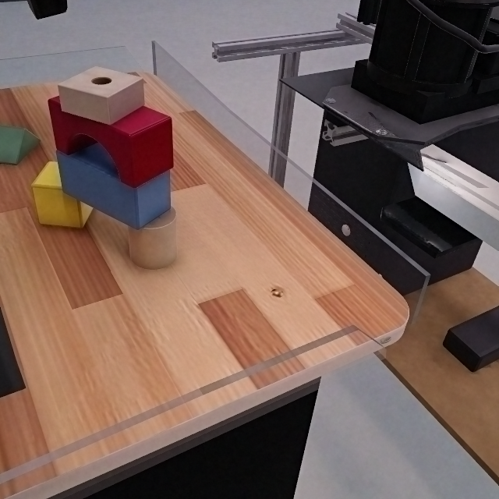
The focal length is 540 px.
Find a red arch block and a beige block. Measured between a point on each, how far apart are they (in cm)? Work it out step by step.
Red arch block: at (138, 160), depth ≈ 26.1 cm
Beige block: at (97, 102), depth ≈ 25.2 cm
Difference in the image plane ≈ 3.1 cm
Depth difference = 26.1 - 25.2 = 0.9 cm
Distance = √(difference in the image plane² + depth difference²) = √(3.1² + 0.9²) = 3.2 cm
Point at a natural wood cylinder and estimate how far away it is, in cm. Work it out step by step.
Pixel: (148, 243)
Opposite edges: (128, 240), (176, 236)
Size in pixels = √((176 - 128)² + (240 - 236)²) = 48 px
Real size ≈ 2.7 cm
Distance = focal length · real size / size in pixels = 540 · 2.7 / 48 = 30.4 cm
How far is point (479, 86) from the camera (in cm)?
44.9
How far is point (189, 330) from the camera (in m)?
0.276
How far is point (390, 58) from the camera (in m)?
0.439
